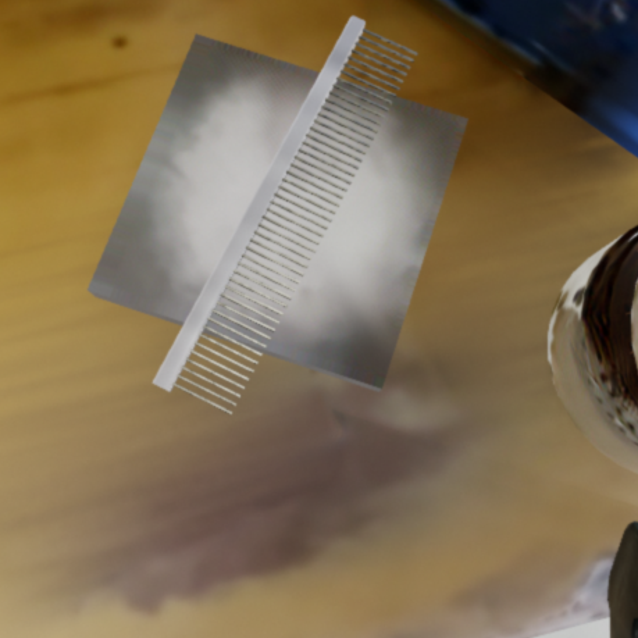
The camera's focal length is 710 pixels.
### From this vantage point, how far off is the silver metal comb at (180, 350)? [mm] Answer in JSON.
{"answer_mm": 233}

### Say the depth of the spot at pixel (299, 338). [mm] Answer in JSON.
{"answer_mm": 242}

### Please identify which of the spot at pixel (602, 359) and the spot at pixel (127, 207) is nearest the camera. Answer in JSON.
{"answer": "spot at pixel (602, 359)"}

